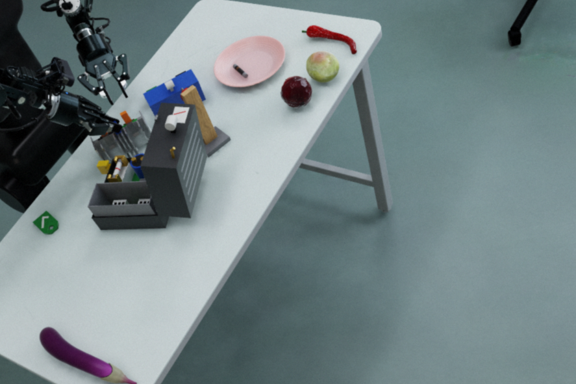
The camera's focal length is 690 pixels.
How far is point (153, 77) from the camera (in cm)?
190.5
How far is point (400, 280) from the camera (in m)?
2.198
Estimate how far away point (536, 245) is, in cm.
214.6
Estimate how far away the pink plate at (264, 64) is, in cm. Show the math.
Real size: about 19.4 cm
Edge pixels: (214, 73), (285, 49)
Size in pixels = sqrt((285 - 214)^2 + (73 - 49)^2) = 75 px
Depth = focal length * real size / size in pixels = 690 * 19.4 / 75 = 178.5 cm
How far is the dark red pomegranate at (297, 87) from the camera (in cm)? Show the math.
Real size: about 7.4 cm
Edge pixels: (291, 106), (301, 76)
Size in pixels = sqrt((301 - 291)^2 + (106 - 76)^2) = 32 px
Depth = focal length * real size / size in pixels = 690 * 7.4 / 32 = 159.6 cm
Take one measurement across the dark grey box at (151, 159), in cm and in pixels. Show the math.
Real size: about 29.6 cm
Edge pixels: (136, 229), (165, 102)
Size in pixels = sqrt((165 - 136)^2 + (229 - 102)^2) = 130 px
